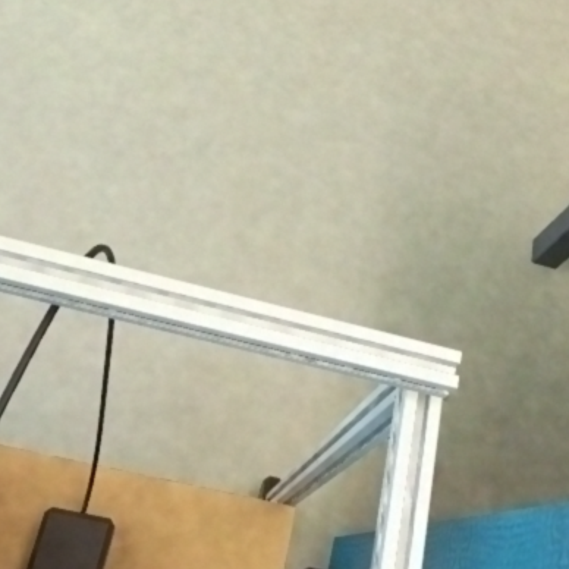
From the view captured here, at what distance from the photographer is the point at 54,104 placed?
1.089 metres

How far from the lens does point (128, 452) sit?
3.055 feet

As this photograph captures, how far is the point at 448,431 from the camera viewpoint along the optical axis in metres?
1.005

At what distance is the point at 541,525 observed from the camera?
1.879 ft

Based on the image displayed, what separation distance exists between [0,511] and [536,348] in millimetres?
700

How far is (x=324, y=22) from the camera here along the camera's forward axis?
1.225 meters

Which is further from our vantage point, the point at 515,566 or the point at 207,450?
the point at 207,450

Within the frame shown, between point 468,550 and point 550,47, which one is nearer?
point 468,550

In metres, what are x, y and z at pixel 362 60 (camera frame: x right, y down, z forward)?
(0.120, -0.339, 1.210)

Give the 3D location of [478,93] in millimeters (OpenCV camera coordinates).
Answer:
(303, -298, 1226)

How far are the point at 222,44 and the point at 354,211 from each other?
317 millimetres

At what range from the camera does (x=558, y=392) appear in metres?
1.053

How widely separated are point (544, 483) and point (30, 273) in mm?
818

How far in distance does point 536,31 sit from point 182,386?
831 millimetres

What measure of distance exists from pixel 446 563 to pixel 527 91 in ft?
2.713

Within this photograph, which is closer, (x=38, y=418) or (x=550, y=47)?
(x=38, y=418)

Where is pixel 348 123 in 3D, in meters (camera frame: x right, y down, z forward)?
(0.094, -0.234, 1.161)

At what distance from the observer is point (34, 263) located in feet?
1.236

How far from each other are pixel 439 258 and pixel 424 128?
8.41 inches

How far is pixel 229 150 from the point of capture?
110.9 centimetres

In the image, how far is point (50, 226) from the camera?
1022mm

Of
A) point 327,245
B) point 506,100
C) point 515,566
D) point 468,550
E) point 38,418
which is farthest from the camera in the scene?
point 506,100

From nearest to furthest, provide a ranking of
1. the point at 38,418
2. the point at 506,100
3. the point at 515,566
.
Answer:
the point at 515,566
the point at 38,418
the point at 506,100
